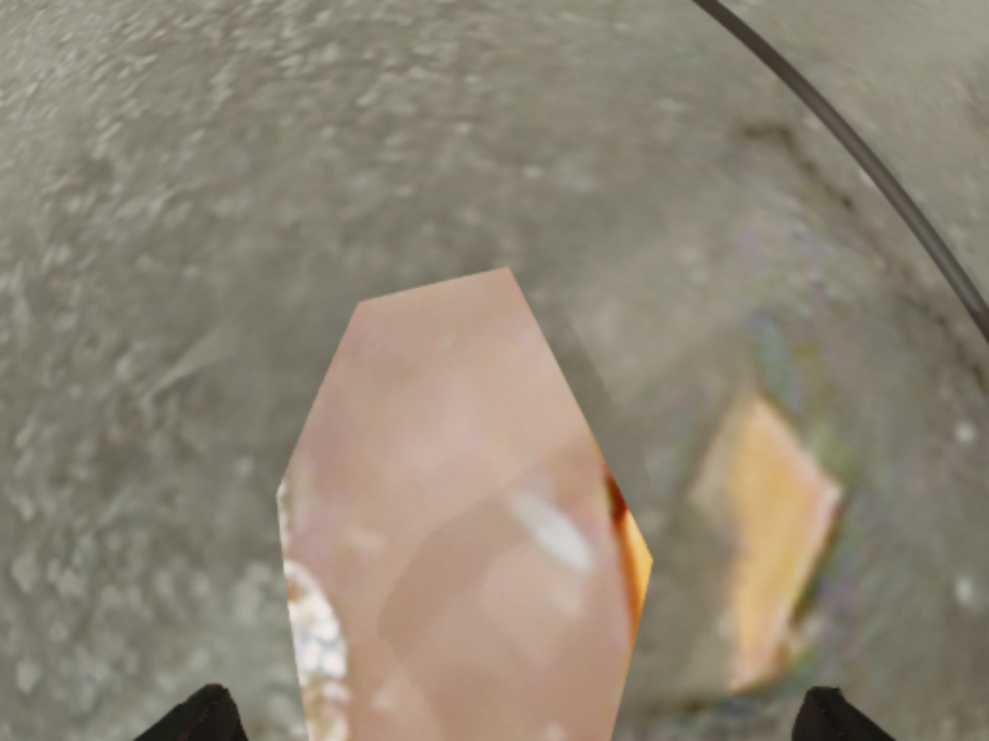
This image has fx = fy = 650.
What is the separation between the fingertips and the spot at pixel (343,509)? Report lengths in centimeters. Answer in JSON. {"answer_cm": 5.7}
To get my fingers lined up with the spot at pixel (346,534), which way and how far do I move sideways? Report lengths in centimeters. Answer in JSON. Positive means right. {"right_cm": -3.4}
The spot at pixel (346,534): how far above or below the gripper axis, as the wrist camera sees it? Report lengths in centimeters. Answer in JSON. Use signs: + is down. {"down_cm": -0.7}
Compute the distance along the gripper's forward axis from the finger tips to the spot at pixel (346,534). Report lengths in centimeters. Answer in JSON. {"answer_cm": 4.0}
